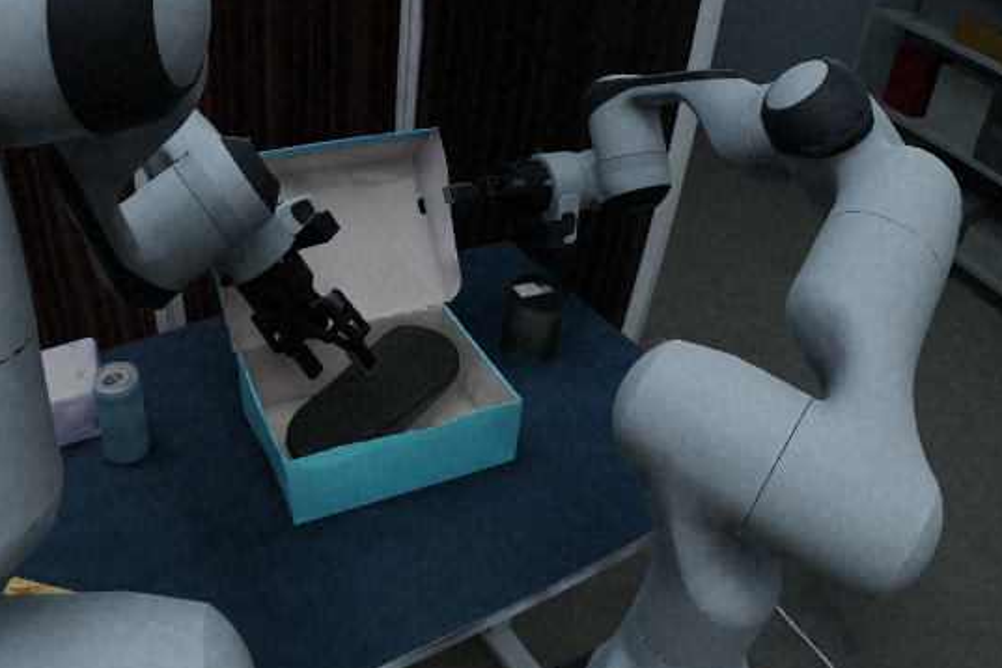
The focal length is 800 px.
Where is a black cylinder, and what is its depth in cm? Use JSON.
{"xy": [534, 297], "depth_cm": 107.7}
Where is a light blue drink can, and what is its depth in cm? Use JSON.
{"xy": [114, 389], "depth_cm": 87.0}
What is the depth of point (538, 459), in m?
0.99
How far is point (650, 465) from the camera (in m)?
0.53
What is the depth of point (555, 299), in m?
1.08
